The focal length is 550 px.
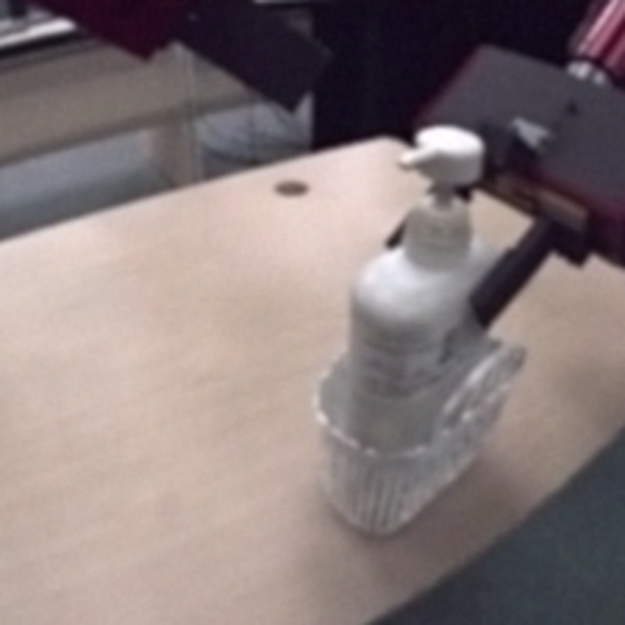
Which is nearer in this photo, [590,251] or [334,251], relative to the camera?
[590,251]

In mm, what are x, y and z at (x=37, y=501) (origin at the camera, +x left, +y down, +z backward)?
(196, 144, -353)

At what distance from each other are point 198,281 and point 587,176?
0.413 meters

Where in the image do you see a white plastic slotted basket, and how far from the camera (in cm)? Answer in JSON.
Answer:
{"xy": [326, 398], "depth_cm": 35.6}

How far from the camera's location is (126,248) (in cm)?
62.3

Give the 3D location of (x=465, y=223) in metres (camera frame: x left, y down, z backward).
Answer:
(-0.076, -0.042, -0.263)

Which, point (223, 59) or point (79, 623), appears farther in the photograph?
point (79, 623)

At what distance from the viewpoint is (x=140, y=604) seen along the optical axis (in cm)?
30.4

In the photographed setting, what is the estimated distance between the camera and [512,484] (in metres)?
0.388

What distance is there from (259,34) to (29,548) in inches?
13.76

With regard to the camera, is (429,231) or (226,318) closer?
(429,231)

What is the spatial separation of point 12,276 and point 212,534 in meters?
0.409

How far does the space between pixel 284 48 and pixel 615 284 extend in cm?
55.5

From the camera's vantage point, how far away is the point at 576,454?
1.339ft

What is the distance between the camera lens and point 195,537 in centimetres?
34.6

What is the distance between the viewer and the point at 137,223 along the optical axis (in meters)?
0.669

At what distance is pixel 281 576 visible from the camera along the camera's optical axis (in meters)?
0.329

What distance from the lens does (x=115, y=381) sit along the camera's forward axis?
0.455m
